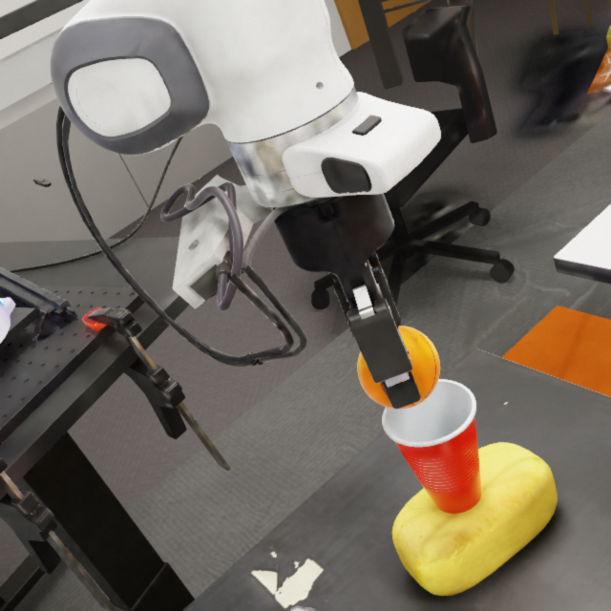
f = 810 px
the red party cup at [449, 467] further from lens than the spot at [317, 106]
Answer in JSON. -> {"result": true}
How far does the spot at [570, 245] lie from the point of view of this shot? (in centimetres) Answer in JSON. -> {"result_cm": 119.5}
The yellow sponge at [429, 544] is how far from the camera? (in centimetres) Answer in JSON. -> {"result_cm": 66.3}
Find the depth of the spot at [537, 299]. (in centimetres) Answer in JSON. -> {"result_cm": 222.1}
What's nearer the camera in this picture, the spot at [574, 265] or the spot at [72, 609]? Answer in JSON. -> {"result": "spot at [574, 265]"}
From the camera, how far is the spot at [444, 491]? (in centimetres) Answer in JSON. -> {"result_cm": 65.5}
